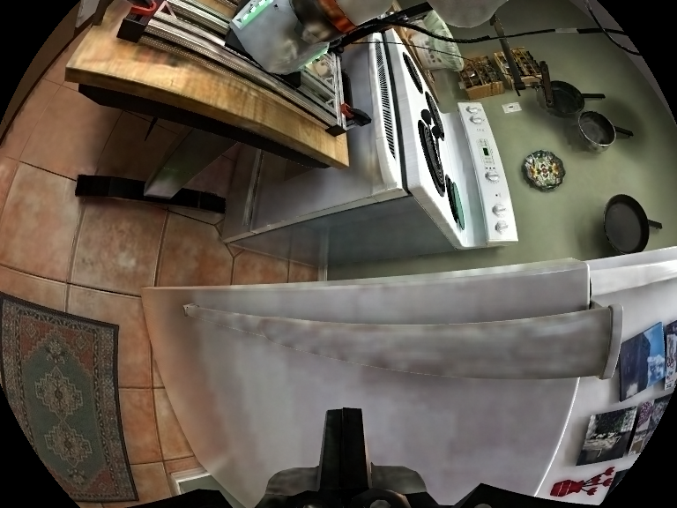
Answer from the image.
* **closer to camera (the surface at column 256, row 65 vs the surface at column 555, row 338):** The surface at column 555, row 338
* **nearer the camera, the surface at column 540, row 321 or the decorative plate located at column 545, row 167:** The surface at column 540, row 321
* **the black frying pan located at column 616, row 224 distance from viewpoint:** 545 mm
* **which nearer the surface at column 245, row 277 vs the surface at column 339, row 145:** The surface at column 339, row 145
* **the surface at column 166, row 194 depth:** 665 mm
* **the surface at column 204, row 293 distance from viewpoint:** 334 mm
